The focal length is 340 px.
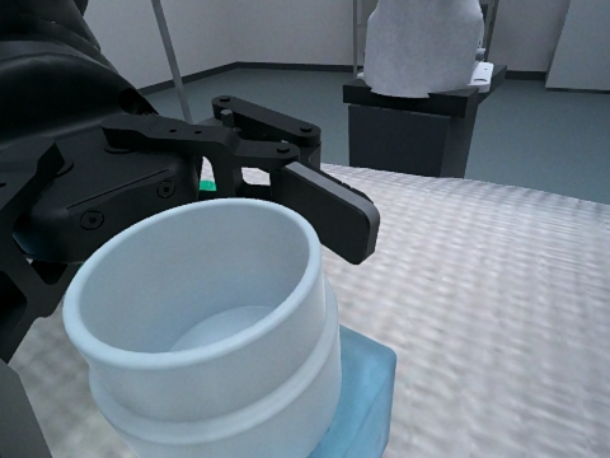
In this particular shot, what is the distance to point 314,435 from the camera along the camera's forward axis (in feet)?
0.227

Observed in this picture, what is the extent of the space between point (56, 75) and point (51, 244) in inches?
2.53

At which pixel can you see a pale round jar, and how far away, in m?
(249, 295), 0.099 m

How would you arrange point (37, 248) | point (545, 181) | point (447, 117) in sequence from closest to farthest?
point (37, 248)
point (447, 117)
point (545, 181)

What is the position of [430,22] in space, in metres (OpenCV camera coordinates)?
(0.142, -0.232, 0.379)

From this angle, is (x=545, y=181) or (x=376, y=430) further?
(x=545, y=181)

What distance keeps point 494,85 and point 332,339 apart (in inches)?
21.41

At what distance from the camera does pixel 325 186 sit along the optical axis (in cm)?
10.9

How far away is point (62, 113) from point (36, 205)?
50 millimetres

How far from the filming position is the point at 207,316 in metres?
0.099

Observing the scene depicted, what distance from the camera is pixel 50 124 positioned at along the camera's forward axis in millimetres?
131

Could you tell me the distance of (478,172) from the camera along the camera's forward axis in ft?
5.711

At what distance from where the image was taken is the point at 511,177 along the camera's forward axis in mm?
1667

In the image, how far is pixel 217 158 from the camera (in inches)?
4.82

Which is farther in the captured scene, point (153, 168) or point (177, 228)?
point (153, 168)

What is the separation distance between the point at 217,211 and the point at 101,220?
0.150ft

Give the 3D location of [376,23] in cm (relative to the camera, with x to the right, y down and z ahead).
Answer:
(9.2, -25.9, 42.8)

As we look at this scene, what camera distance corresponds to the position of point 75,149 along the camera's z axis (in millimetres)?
125
